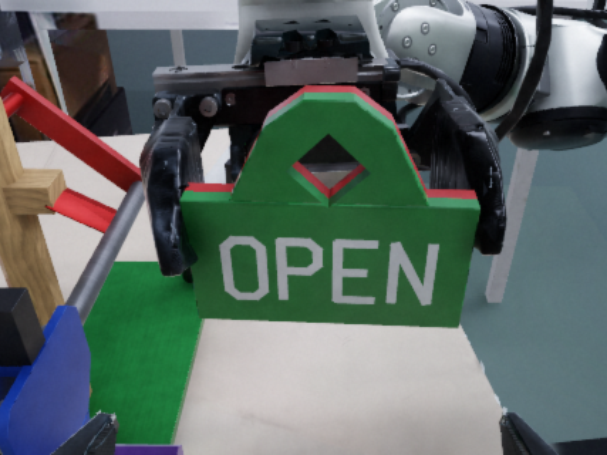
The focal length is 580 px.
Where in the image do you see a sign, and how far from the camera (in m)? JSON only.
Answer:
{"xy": [371, 238], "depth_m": 0.131}

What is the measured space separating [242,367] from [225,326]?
0.05m

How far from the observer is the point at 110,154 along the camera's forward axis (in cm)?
33.6

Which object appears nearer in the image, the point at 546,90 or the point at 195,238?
the point at 195,238

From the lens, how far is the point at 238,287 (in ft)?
0.47

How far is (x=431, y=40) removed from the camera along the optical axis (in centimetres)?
28.6

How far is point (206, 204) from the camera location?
5.09 inches

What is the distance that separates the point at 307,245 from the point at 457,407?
30.9cm

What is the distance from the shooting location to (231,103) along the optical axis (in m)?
0.19

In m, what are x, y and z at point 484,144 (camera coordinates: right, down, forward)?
(0.044, -0.020, 0.139)

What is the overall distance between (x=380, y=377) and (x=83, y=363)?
241 mm

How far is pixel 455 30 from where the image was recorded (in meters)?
0.29

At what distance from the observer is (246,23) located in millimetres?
207

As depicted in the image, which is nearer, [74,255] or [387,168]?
[387,168]

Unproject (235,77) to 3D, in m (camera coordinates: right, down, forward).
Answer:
(-0.022, -0.048, 0.187)

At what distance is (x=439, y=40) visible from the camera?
28.9cm

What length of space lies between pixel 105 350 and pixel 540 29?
361mm
